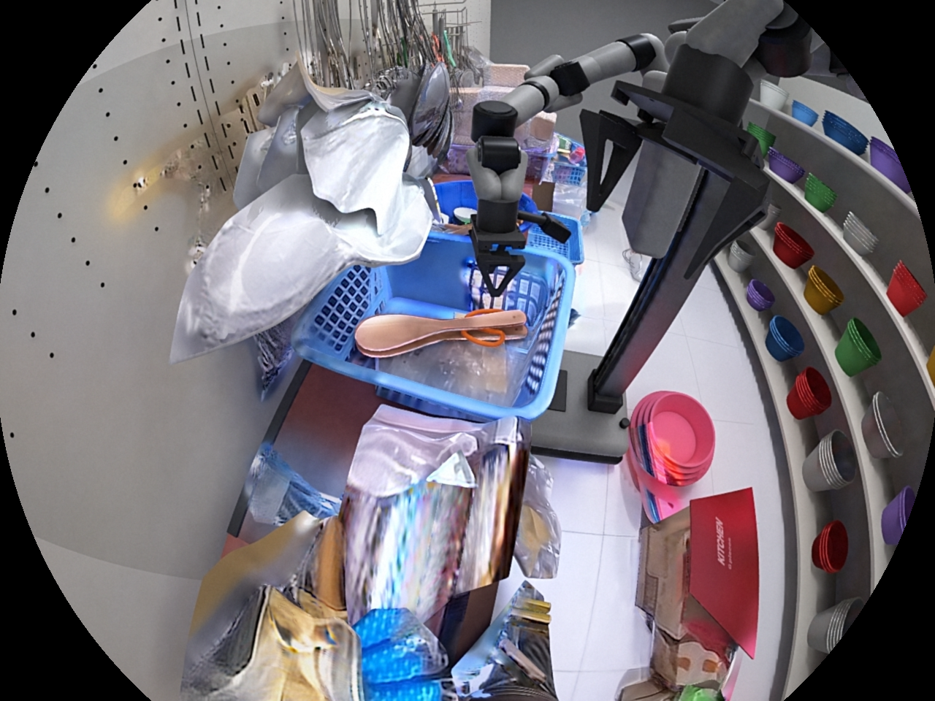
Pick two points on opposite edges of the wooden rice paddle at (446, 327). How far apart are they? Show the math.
Actual size ≈ 31.9 cm
Edges: (355, 334), (526, 321)
Size in the image = √((526 − 355)² + (334 − 321)²) = 171 px
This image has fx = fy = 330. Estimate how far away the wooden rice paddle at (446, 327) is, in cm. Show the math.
Depth = focal length × actual size ÷ size in the image = 330 × 31.9 ÷ 171 = 61.6 cm
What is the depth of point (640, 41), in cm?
40.0
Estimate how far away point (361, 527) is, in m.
0.32
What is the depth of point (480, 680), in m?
0.43
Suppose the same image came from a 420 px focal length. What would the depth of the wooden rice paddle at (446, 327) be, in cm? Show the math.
Depth = focal length × actual size ÷ size in the image = 420 × 31.9 ÷ 171 = 78.4 cm
